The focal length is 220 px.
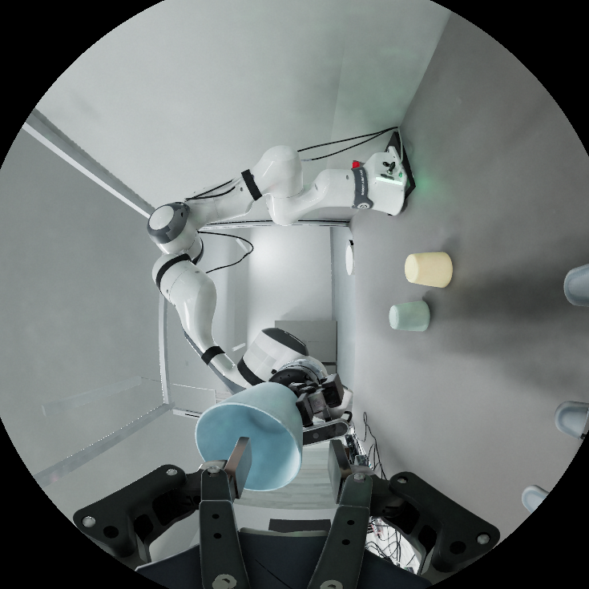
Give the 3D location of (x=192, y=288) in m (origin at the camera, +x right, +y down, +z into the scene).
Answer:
(-0.217, -0.012, 0.440)

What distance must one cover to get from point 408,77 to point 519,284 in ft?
1.789

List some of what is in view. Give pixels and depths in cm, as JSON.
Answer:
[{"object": "yellow cup", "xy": [421, 267], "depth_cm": 36.7}, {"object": "green cup", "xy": [408, 320], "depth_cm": 45.3}]

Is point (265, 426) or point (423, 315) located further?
point (423, 315)

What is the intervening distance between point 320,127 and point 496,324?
685 mm

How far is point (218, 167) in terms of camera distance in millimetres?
746

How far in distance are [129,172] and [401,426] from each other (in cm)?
136.9

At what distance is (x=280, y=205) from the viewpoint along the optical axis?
0.577 m

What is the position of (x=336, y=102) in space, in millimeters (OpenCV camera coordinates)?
(116, -531, 446)

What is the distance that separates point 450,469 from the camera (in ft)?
0.859

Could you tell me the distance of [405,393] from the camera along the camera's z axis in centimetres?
53.4

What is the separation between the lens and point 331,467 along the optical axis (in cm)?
9.9

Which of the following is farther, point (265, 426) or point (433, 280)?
point (433, 280)

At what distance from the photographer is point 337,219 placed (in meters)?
1.244

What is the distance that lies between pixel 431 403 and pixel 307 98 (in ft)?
2.728

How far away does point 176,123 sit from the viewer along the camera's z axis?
1.553 ft

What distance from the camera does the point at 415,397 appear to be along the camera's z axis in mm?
476
